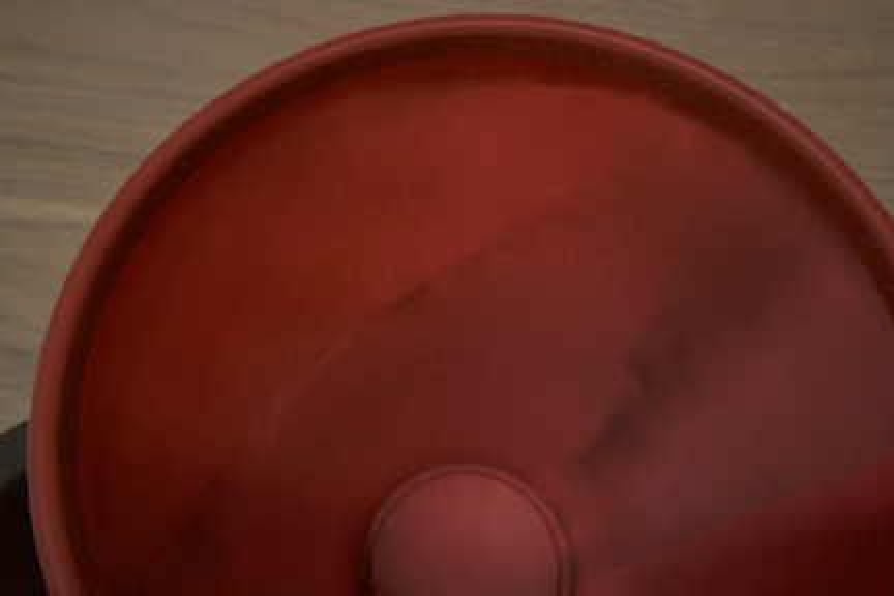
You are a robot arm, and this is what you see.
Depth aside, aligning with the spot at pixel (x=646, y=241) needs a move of 21 mm to the right and 19 mm up.
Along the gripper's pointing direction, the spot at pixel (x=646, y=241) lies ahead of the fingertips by 12 mm.
